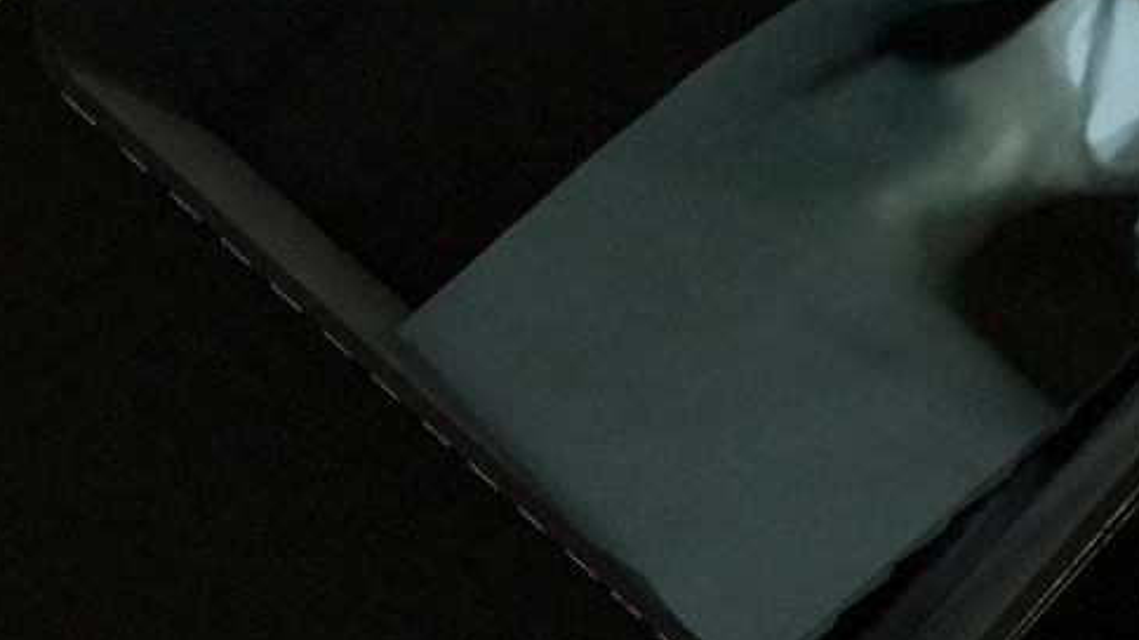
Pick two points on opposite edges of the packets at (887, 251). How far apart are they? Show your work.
Actual size ≈ 15.2 cm
Edges: (713, 56), (1051, 435)
Size in the image = √((1051 - 713)² + (435 - 56)²) = 508 px
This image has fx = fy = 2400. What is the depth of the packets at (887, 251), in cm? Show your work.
Distance from the camera = focal length · actual size / size in the image = 2400 · 15.2 / 508 = 71.8 cm
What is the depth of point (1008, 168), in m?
0.684
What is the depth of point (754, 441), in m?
0.662
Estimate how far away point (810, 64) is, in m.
0.702
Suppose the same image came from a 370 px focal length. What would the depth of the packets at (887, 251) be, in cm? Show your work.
Distance from the camera = focal length · actual size / size in the image = 370 · 15.2 / 508 = 11.1 cm
